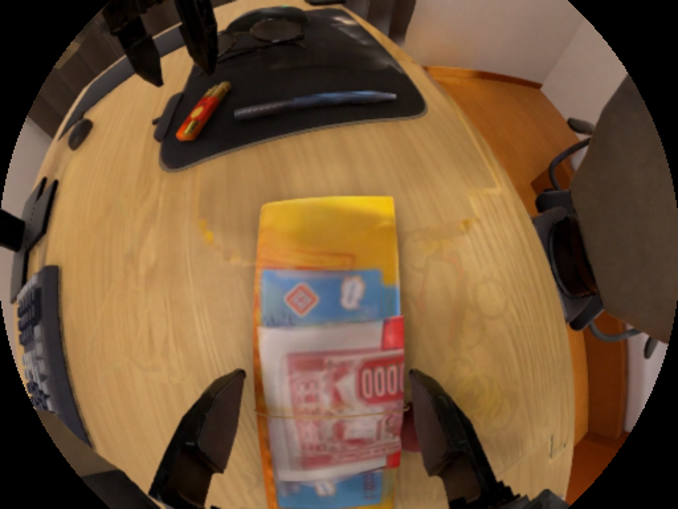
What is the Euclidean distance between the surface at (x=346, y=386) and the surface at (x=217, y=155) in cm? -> 18.5
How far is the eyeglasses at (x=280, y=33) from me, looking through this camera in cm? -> 17.4
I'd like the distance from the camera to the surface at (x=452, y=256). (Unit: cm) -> 14.0
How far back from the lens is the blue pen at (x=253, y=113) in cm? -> 16.1
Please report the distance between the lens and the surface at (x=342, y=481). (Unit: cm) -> 9.0
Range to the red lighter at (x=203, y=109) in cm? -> 16.0
